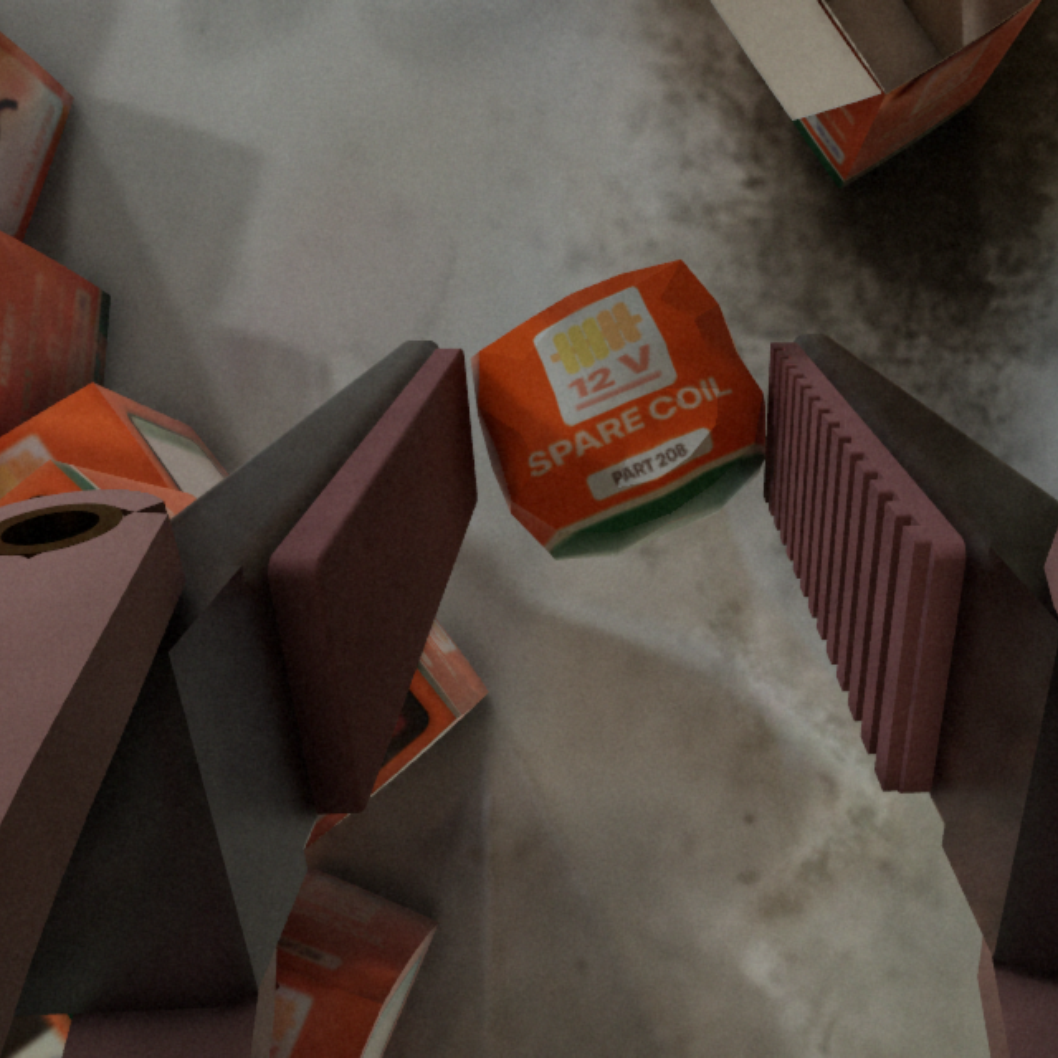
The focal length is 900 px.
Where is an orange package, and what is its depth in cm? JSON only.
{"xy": [562, 410], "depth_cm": 9.8}
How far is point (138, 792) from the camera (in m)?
0.04
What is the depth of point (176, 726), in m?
0.04
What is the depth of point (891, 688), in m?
0.06
